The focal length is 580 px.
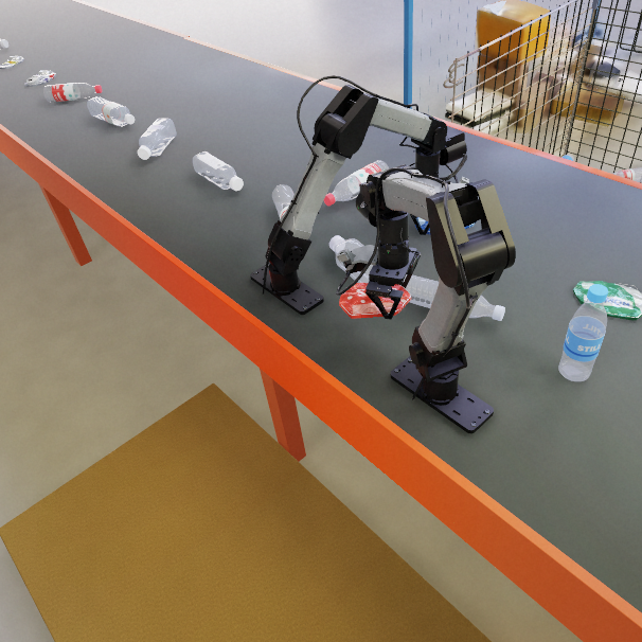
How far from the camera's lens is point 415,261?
1.107m

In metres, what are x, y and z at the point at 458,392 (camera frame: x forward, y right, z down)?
(1.066, 0.252, 0.131)

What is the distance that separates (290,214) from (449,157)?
0.423 m

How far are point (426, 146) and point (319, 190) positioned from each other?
0.976 ft

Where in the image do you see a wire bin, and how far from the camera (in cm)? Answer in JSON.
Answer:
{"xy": [587, 43], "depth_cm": 240.0}

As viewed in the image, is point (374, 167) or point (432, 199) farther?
point (374, 167)

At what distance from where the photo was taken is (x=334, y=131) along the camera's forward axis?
45.82 inches

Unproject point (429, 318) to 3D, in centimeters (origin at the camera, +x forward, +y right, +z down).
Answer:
(95.2, 17.8, -0.4)

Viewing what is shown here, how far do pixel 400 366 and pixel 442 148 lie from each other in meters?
0.534

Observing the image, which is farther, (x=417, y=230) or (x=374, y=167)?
(x=374, y=167)

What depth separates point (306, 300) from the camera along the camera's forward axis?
4.300 ft

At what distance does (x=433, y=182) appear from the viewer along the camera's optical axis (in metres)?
0.846

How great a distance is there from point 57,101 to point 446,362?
2.097 metres

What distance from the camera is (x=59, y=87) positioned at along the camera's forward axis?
2340 mm

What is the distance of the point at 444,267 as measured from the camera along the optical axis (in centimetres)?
79.4

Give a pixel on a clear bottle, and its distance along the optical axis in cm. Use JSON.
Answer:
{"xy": [576, 364], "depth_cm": 104.7}

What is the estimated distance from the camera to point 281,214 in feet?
4.986

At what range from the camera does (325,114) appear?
1.201 metres

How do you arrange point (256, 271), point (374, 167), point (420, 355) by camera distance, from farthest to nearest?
point (374, 167)
point (256, 271)
point (420, 355)
